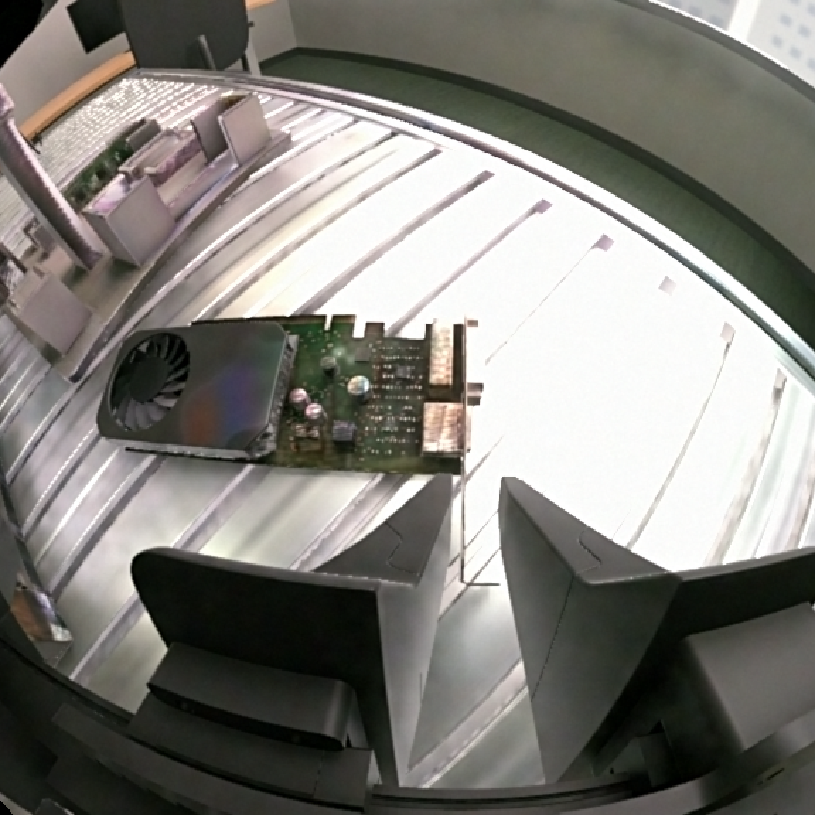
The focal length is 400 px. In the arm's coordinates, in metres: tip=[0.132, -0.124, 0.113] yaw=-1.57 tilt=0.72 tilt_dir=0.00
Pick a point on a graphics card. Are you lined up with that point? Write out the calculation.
Graphics card: pixel (300, 386)
Going straight down, the gripper lands at: (466, 509)
Error right in the image ≈ -0.065 m
Error up in the image ≈ 0.042 m
Image right, in the arm's axes = (cos(yaw), sin(yaw)) = (cos(-1.57), sin(-1.57)) = (0.001, -1.000)
Image up, in the arm's axes = (-sin(yaw), cos(yaw)) = (1.000, 0.001)
Move = error right × image right + error up × image up = -0.065 × (0.001, -1.000) + 0.042 × (1.000, 0.001) = (0.042, 0.065) m
Target = tip + move = (0.132, -0.124) + (0.042, 0.065) = (0.174, -0.059) m
Distance to move = √(0.042² + 0.065²) = 0.077 m
Lined up (within 0.02 m)? 0.077 ≥ 0.02, so no
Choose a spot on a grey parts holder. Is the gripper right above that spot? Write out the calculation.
Grey parts holder: pixel (159, 181)
Going straight down, the gripper lands at: (466, 509)
Error right in the image ≈ -0.219 m
Error up in the image ≈ 0.202 m
Image right, in the arm's axes = (cos(yaw), sin(yaw)) = (cos(-1.57), sin(-1.57)) = (0.001, -1.000)
Image up, in the arm's axes = (-sin(yaw), cos(yaw)) = (1.000, 0.001)
Move = error right × image right + error up × image up = -0.219 × (0.001, -1.000) + 0.202 × (1.000, 0.001) = (0.202, 0.219) m
Target = tip + move = (0.132, -0.124) + (0.202, 0.219) = (0.334, 0.095) m
Distance to move = √(0.202² + 0.219²) = 0.298 m
Lined up (within 0.02 m)? 0.298 ≥ 0.02, so no
